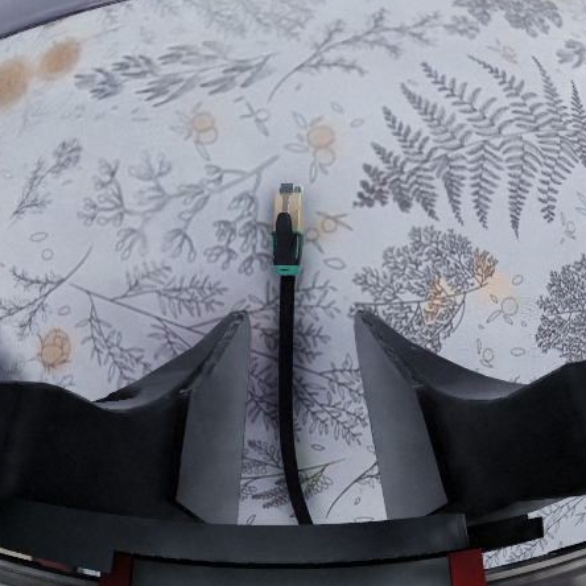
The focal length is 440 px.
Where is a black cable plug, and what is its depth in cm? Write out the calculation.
Position in the image: (284, 197)
Endpoints: (287, 182), (287, 274)
Size in the image = 274 - 182 = 92 px
Actual size ≈ 3.9 cm
Distance = focal length * actual size / size in the image = 440 * 3.9 / 92 = 18.7 cm
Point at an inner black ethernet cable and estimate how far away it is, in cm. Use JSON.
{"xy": [287, 291], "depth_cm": 18.8}
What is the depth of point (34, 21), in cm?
22.8
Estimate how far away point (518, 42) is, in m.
0.204
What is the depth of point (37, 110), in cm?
20.0
